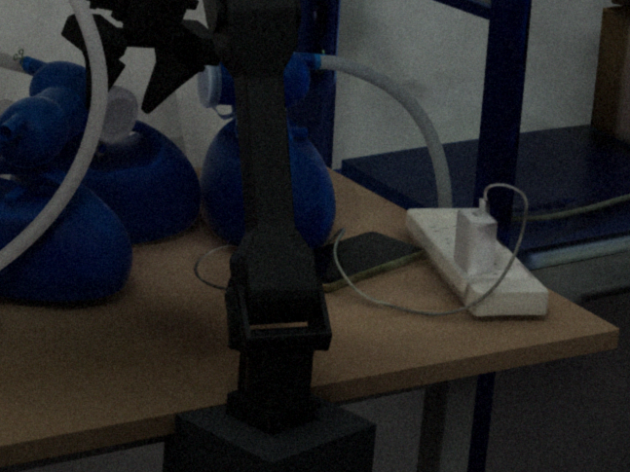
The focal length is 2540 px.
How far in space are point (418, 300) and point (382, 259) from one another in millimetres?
89

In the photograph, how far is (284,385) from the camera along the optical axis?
7.674ft

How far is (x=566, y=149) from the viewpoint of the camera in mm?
3268

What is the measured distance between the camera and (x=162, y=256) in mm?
2745

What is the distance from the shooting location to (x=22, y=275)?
2564mm

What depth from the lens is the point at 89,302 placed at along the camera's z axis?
2608mm

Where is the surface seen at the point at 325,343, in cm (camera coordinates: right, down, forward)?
(1.0, 9.9, 234.4)

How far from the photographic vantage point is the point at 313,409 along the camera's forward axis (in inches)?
93.40

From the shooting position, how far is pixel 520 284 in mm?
2657

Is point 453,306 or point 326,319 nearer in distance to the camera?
point 326,319

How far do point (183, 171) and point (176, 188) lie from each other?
0.02m

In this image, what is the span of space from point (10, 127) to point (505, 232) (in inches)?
24.84

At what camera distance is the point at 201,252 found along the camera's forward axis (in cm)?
276.5

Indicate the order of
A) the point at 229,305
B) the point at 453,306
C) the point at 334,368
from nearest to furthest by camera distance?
the point at 229,305
the point at 334,368
the point at 453,306

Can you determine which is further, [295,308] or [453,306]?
[453,306]

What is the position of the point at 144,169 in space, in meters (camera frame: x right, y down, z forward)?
(-0.185, -0.072, 2.748)

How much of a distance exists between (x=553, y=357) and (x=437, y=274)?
200 mm
